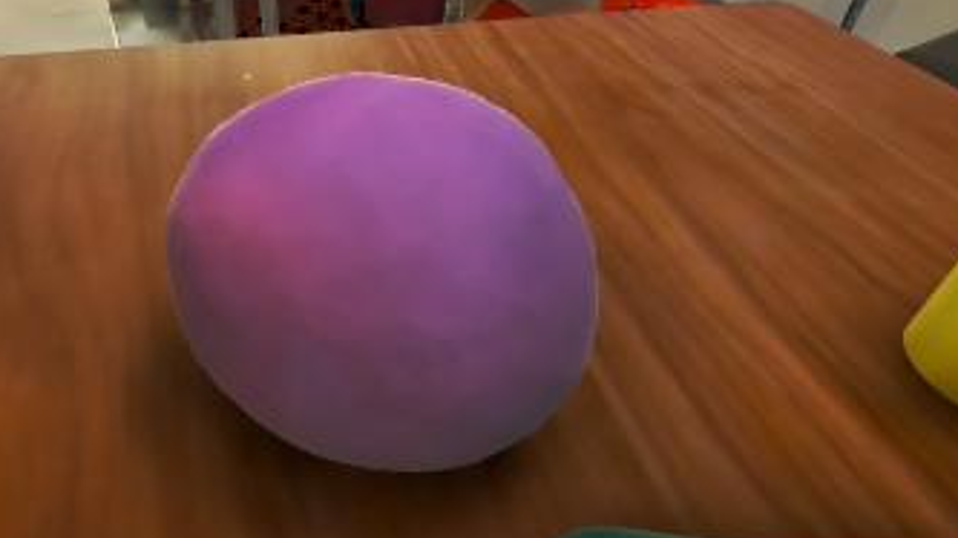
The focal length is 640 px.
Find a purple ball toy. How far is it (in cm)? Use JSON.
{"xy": [366, 214], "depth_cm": 7.6}
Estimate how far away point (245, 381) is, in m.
0.085
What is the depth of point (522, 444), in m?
0.113
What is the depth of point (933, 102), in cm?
21.8
